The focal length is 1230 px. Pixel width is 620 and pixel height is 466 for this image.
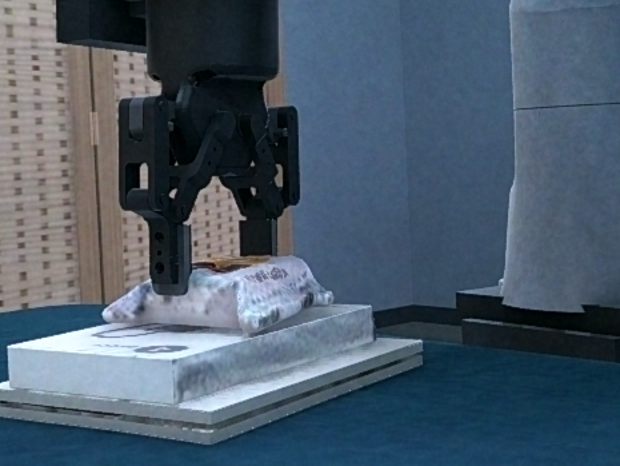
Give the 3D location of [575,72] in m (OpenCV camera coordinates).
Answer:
(0.181, -0.109, 0.848)

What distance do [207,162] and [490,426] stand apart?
20.2 cm

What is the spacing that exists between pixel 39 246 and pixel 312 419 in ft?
3.544

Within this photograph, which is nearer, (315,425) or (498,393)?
(315,425)

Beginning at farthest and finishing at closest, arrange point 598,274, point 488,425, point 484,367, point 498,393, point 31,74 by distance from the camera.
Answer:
point 31,74 → point 598,274 → point 484,367 → point 498,393 → point 488,425

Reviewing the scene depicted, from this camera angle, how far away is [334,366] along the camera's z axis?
2.162ft

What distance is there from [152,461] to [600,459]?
18.7 centimetres

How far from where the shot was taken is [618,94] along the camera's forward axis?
2.771 ft

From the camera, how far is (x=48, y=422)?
24.13 inches

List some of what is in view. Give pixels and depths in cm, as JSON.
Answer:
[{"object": "white wrapped snack packet", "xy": [212, 285], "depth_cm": 64.1}]

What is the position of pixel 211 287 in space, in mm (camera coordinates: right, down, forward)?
(-52, 29, 641)

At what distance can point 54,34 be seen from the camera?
1.632m

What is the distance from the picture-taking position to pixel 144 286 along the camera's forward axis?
66.4 cm

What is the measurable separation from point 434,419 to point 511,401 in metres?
0.055

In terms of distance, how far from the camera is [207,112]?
2.171 feet

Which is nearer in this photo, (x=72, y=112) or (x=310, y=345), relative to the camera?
(x=310, y=345)

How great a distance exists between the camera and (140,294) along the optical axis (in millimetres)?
666

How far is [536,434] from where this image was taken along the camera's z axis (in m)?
0.557
